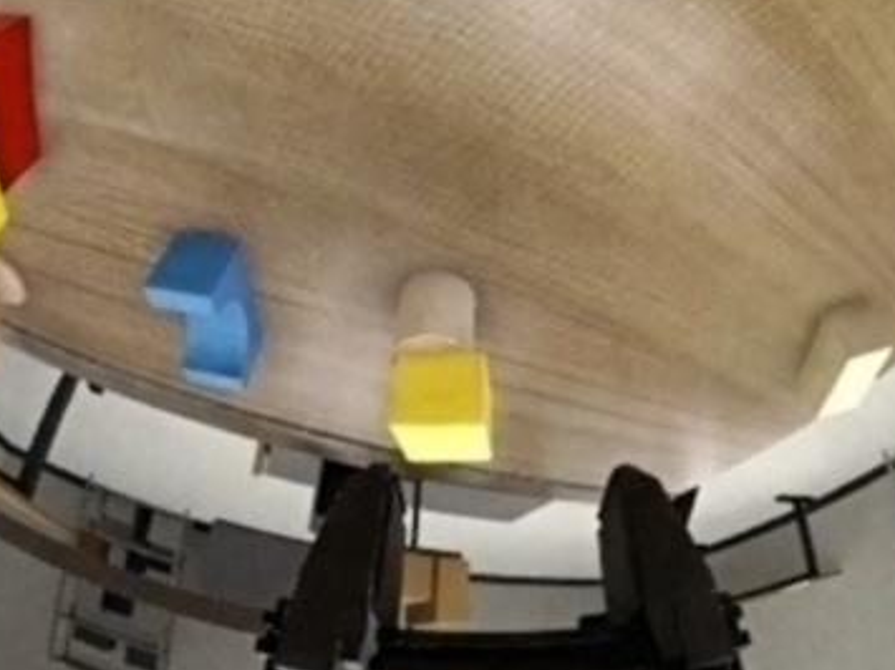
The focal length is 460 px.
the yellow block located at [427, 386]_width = 31mm
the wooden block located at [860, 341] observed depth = 165mm
